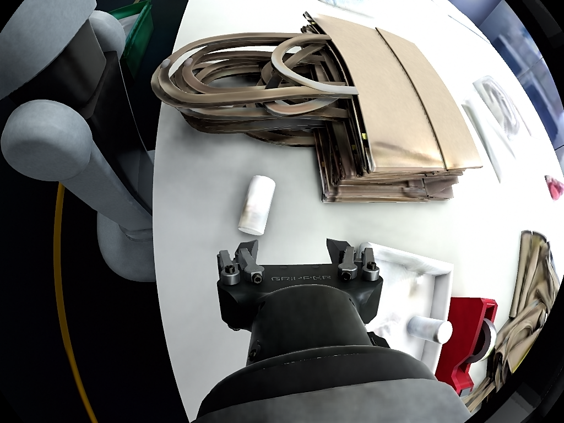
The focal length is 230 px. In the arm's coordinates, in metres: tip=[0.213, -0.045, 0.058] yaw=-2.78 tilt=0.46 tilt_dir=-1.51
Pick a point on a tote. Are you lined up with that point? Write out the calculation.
Tote: at (389, 126)
Where the gripper would land: (279, 248)
Gap right in the picture ≈ 0.137 m
Gap up in the picture ≈ 0.151 m
Picture right, in the arm's axes = (cos(yaw), sin(yaw)) = (cos(-2.78), sin(-2.78)) = (-0.935, -0.354)
Picture up, in the arm's axes = (-sin(yaw), cos(yaw)) = (0.354, -0.935)
Move = gap right * picture right + gap up * picture up = 0.137 * (-0.935, -0.354) + 0.151 * (0.354, -0.935) = (-0.075, -0.190) m
Goal = tip + move = (0.213, -0.045) + (-0.075, -0.190) = (0.138, -0.235) m
Length of the move = sqrt((-0.075)^2 + (-0.190)^2) = 0.204 m
Lined up (within 0.02 m)? 0.204 >= 0.02, so no
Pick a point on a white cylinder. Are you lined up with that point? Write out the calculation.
White cylinder: at (260, 193)
Where the gripper would land: (279, 248)
Gap right in the picture ≈ -0.030 m
Gap up in the picture ≈ 0.069 m
Picture right, in the arm's axes = (cos(yaw), sin(yaw)) = (cos(-2.78), sin(-2.78)) = (-0.935, -0.354)
Picture up, in the arm's axes = (-sin(yaw), cos(yaw)) = (0.354, -0.935)
Move = gap right * picture right + gap up * picture up = -0.030 * (-0.935, -0.354) + 0.069 * (0.354, -0.935) = (0.052, -0.054) m
Goal = tip + move = (0.213, -0.045) + (0.052, -0.054) = (0.265, -0.099) m
Length of the move = sqrt(0.052^2 + (-0.054)^2) = 0.075 m
Lined up (within 0.02 m)? 0.075 >= 0.02, so no
